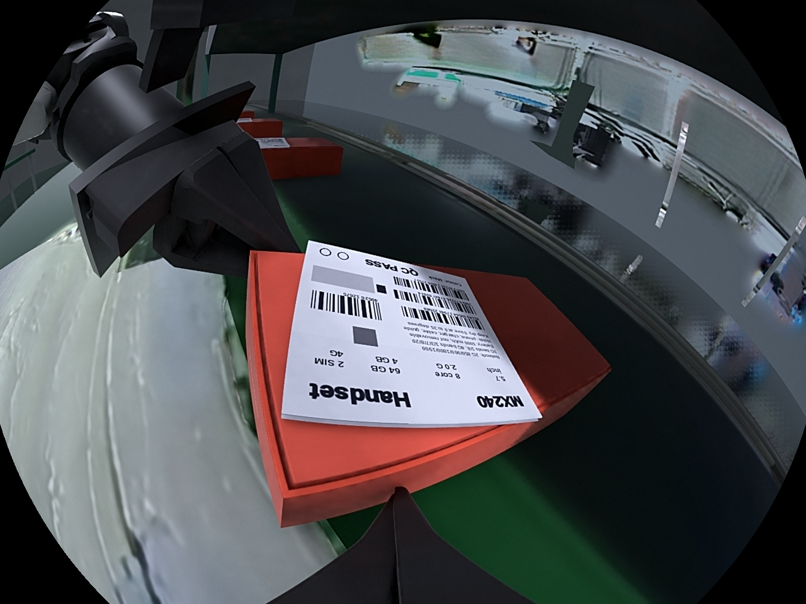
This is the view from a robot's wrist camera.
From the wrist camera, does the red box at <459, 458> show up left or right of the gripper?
right
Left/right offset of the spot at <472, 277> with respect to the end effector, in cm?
right by 3.9cm
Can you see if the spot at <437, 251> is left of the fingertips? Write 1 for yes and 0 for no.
0
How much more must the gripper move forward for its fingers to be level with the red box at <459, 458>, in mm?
around 6mm
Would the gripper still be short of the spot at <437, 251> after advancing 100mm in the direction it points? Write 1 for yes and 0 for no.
1
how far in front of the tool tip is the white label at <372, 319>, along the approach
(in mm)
around 19mm
